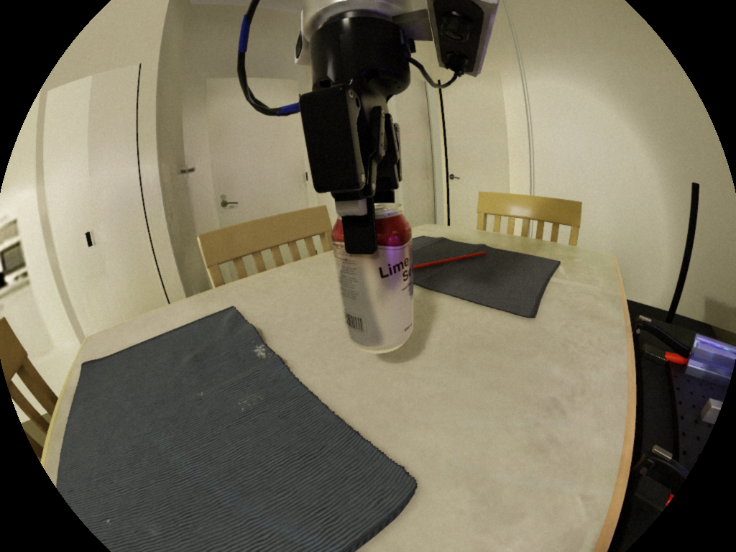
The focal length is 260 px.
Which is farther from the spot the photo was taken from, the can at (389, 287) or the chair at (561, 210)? chair
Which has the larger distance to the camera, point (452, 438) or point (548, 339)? point (548, 339)
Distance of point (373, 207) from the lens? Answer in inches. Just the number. 6.4
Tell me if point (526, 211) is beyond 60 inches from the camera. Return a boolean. False
